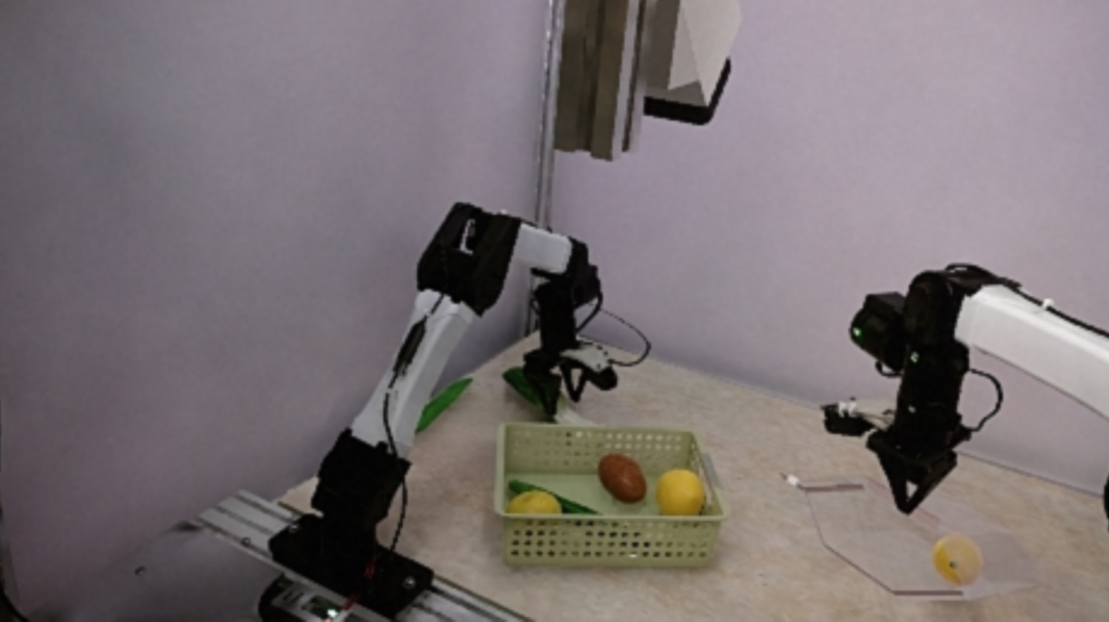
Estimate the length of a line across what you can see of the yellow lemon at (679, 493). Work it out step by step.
Physical size ≈ 6.6 cm
Opposite edges: (656, 493), (703, 493)
Size in pixels = 703 - 656 = 47 px
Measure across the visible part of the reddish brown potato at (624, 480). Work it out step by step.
Physical size ≈ 8.2 cm
Opposite edges: (602, 458), (643, 498)
Size in pixels = √((643 - 602)² + (498 - 458)²) = 57 px
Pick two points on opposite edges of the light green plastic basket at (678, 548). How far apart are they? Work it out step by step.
Physical size ≈ 29.6 cm
Opposite edges: (494, 494), (722, 494)
Size in pixels = 722 - 494 = 228 px
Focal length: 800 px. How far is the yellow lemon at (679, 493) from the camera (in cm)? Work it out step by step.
Depth = focal length × physical size / size in pixels = 800 × 6.6 / 47 = 112.3 cm
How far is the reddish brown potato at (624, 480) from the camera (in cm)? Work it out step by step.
Depth = focal length × physical size / size in pixels = 800 × 8.2 / 57 = 115.1 cm
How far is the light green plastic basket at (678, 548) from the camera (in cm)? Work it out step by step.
Depth = focal length × physical size / size in pixels = 800 × 29.6 / 228 = 103.9 cm
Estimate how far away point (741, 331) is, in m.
1.53
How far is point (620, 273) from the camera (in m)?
1.61
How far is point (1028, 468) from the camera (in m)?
1.37
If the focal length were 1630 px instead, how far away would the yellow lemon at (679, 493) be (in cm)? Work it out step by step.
Depth = focal length × physical size / size in pixels = 1630 × 6.6 / 47 = 228.9 cm
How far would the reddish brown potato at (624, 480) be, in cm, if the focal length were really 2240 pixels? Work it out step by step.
Depth = focal length × physical size / size in pixels = 2240 × 8.2 / 57 = 322.2 cm
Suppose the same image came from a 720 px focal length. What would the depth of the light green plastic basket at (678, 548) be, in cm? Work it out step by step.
Depth = focal length × physical size / size in pixels = 720 × 29.6 / 228 = 93.5 cm
